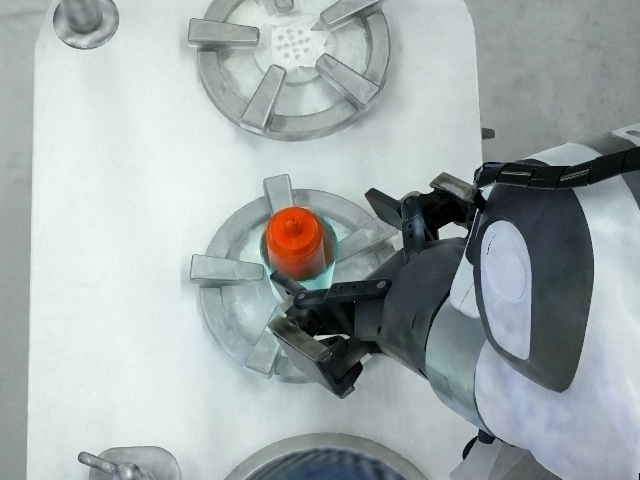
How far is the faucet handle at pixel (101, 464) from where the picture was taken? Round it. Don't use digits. One hundred forty centimetres
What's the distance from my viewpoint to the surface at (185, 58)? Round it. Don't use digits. One hundred fifty-seven centimetres
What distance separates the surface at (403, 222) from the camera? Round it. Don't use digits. One hundred thirty-one centimetres
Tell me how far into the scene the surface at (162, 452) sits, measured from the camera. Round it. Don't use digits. One hundred forty-six centimetres
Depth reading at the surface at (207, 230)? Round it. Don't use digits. One hundred fifty-three centimetres
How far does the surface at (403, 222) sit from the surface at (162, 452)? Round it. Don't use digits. Twenty-five centimetres
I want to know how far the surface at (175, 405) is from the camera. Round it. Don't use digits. One hundred forty-eight centimetres
